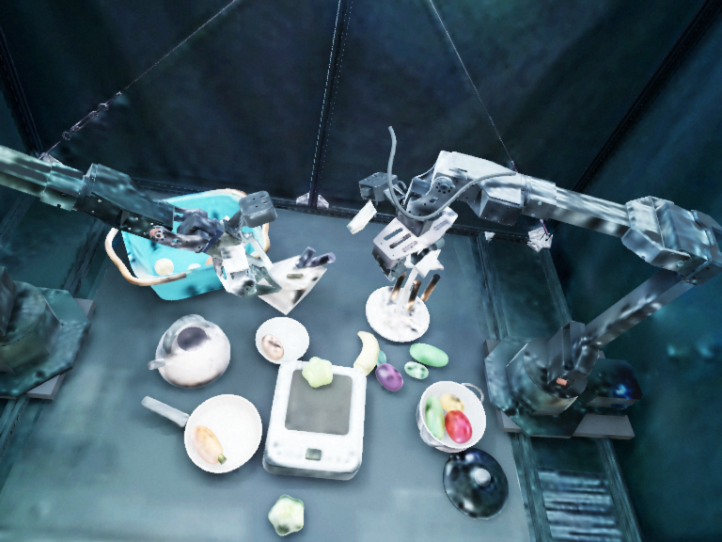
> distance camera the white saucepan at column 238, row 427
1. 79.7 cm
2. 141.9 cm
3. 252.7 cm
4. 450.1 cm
1
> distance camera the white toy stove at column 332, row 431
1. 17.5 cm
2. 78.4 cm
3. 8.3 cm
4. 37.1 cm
2
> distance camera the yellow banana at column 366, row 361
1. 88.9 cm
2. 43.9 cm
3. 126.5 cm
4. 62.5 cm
1
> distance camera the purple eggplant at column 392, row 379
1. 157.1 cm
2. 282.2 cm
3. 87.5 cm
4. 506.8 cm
3
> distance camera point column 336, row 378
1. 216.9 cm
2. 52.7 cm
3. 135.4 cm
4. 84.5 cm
4
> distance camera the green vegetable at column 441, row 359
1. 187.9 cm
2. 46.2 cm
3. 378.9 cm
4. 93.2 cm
4
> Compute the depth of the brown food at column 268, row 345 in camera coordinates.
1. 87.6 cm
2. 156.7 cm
1
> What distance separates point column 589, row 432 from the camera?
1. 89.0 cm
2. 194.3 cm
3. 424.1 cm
1
